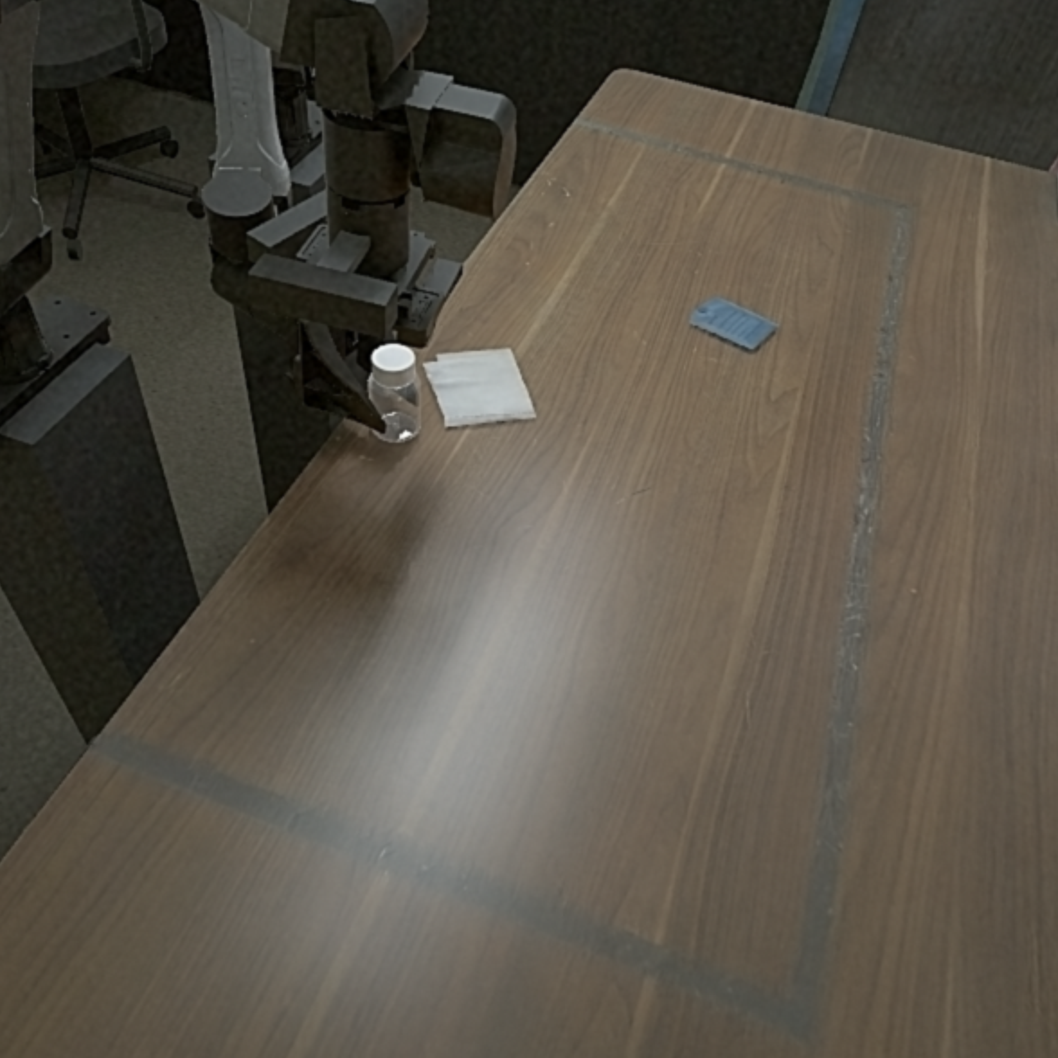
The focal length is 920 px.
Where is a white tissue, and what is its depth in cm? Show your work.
Location: (463, 385)
Edge pixels: (434, 391), (523, 382)
Size in pixels = √((523 - 434)² + (391 - 382)²) = 89 px
Actual size ≈ 8.9 cm
Distance from the camera = focal length · actual size / size in pixels = 920 · 8.9 / 89 = 92.0 cm
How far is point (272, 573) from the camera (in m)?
0.72
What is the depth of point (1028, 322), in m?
1.05
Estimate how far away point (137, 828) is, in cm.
58.1
